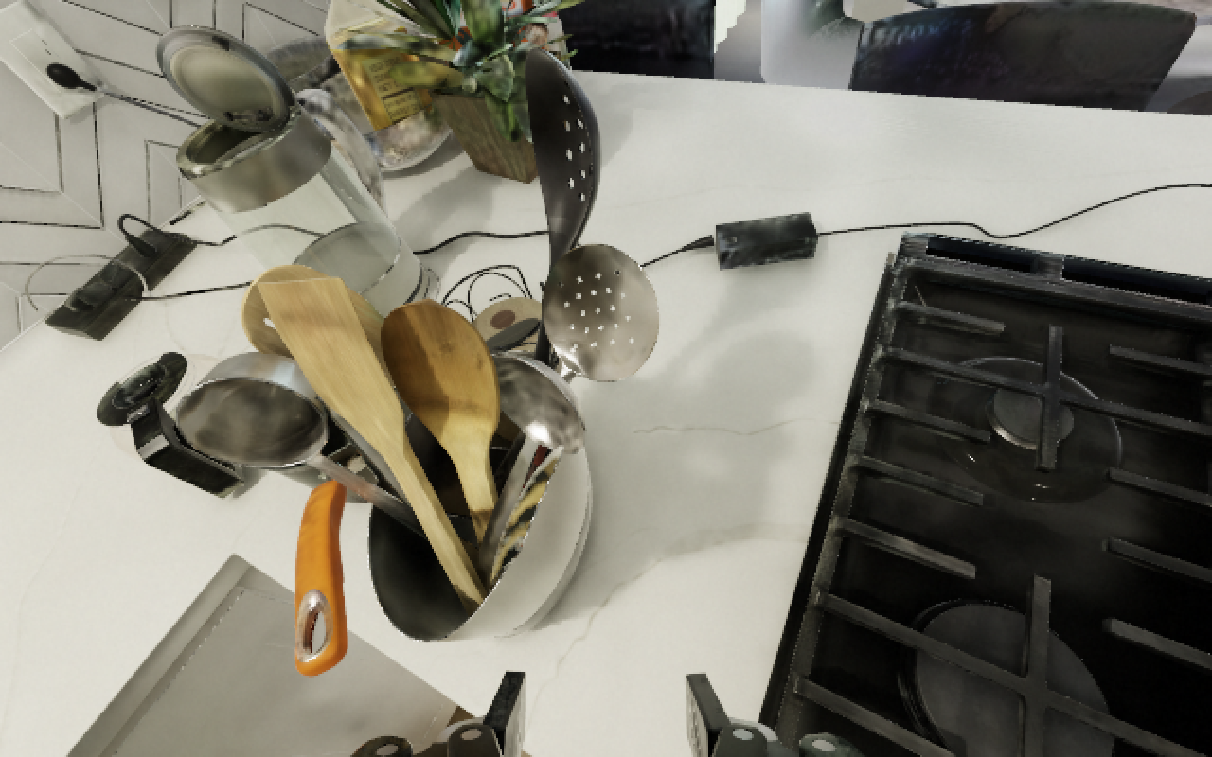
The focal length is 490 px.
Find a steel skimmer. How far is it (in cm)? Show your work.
Pixel: (593, 260)
Edge pixels: (594, 244), (606, 382)
Apparent size = √((606 − 594)² + (382 − 244)²) = 139 px
Real size ≈ 8.5 cm
Distance from the camera = focal length × real size ÷ apparent size = 490 × 8.5 ÷ 139 = 30.0 cm
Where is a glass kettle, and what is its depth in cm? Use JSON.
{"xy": [275, 188], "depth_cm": 47.0}
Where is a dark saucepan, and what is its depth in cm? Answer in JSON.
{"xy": [311, 585], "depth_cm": 30.7}
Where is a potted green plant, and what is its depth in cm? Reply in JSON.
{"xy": [476, 86], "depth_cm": 66.0}
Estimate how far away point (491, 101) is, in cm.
61.0
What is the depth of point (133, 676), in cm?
44.6
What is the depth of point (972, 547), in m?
0.408
